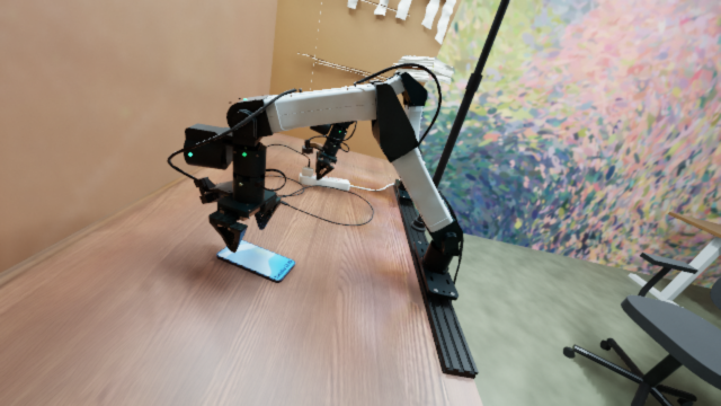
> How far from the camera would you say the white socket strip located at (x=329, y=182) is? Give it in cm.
approximately 102.9cm
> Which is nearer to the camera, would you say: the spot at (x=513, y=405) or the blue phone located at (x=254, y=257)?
the blue phone located at (x=254, y=257)
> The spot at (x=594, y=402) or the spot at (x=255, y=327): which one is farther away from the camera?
the spot at (x=594, y=402)
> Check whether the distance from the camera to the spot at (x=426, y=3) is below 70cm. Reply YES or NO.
NO
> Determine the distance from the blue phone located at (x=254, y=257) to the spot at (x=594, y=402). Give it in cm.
approximately 182.8cm
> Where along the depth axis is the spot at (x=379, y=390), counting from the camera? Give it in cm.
approximately 40.9cm
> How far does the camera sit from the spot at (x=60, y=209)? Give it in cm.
approximately 49.8cm
